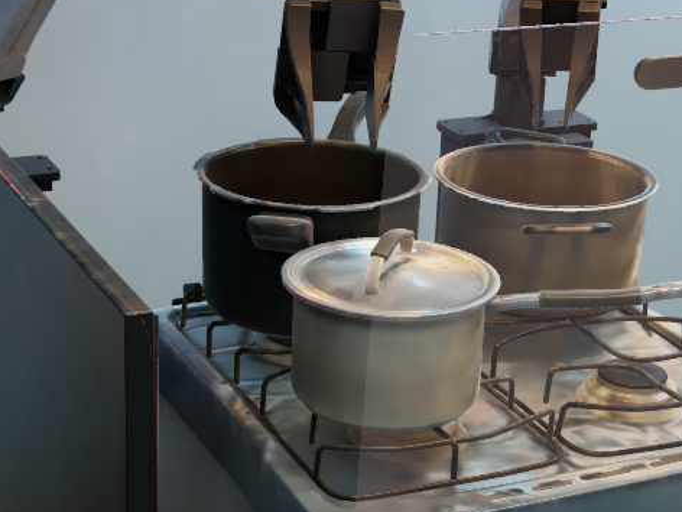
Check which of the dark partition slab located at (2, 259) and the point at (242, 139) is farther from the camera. The point at (242, 139)
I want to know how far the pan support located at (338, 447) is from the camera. 1.44 meters
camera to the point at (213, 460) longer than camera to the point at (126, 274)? No
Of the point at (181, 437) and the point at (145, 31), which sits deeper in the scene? The point at (145, 31)
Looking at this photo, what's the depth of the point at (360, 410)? 1.46 meters
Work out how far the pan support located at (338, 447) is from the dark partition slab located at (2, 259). 0.31 meters
